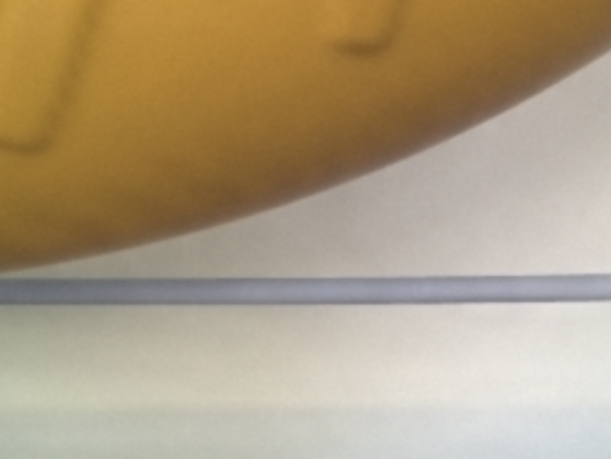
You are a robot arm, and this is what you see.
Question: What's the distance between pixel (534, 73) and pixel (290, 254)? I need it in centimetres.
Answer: approx. 5.6 cm

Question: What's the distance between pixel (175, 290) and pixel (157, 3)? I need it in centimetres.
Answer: approx. 6.4 cm

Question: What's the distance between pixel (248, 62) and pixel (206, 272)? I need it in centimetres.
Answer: approx. 6.4 cm

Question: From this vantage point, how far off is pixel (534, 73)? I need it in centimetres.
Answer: approx. 11.8 cm

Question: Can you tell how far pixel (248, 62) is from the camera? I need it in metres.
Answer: approx. 0.106 m

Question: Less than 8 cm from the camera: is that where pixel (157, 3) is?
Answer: no

